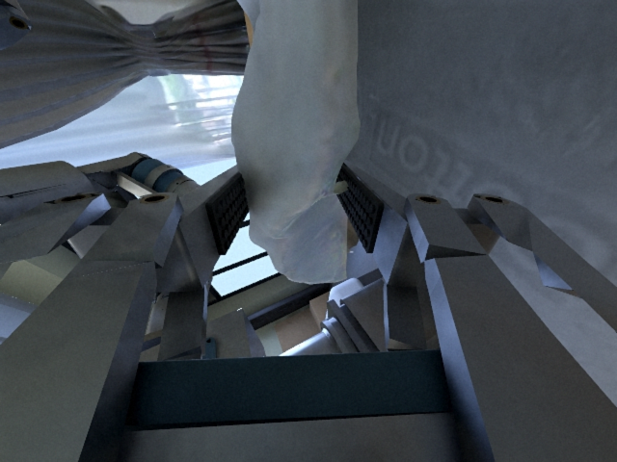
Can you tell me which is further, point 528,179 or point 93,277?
point 528,179

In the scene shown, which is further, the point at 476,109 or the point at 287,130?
the point at 476,109

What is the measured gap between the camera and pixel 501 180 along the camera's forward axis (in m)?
0.175

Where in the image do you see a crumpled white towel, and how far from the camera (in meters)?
[312,70], 0.044 meters

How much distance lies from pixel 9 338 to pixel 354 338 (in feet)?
1.212

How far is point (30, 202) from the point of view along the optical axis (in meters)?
0.229

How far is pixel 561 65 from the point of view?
0.127 metres

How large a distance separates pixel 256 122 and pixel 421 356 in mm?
70

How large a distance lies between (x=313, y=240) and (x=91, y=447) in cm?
14.5

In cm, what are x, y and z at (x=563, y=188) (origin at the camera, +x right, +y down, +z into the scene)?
(19.5, -3.3, 14.4)

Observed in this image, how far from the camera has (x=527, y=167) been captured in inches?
6.20

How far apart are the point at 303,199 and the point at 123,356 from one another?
6.8 centimetres

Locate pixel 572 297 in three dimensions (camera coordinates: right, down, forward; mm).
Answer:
(223, 57, 160)

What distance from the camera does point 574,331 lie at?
0.165 metres

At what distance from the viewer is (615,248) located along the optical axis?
5.21 inches

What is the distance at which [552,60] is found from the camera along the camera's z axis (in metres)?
0.130

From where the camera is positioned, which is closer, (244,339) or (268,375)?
(268,375)

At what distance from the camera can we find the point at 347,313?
37.5 cm
